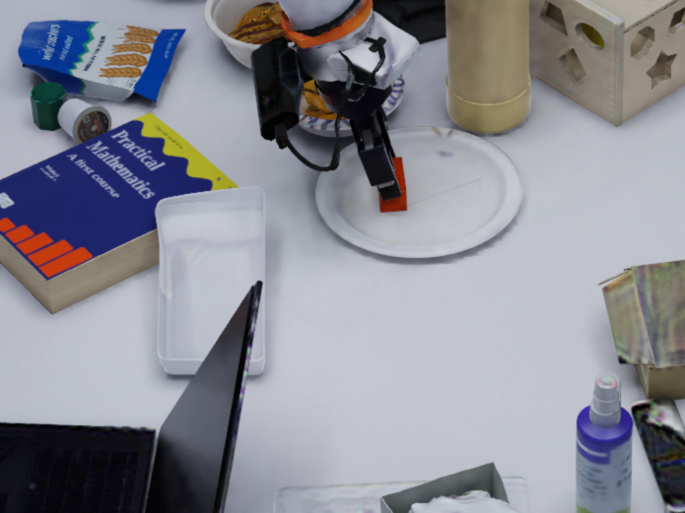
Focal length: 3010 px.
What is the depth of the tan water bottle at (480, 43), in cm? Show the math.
Real size ≈ 9.0 cm
Edge pixels: (446, 44), (529, 42)
Size in pixels = sqrt((529 - 446)^2 + (44 - 42)^2) = 83 px
Depth = focal length * real size / size in pixels = 3010 * 9.0 / 83 = 326.4 cm
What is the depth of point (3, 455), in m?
2.936
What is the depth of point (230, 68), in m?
3.428
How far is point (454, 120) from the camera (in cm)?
332.4
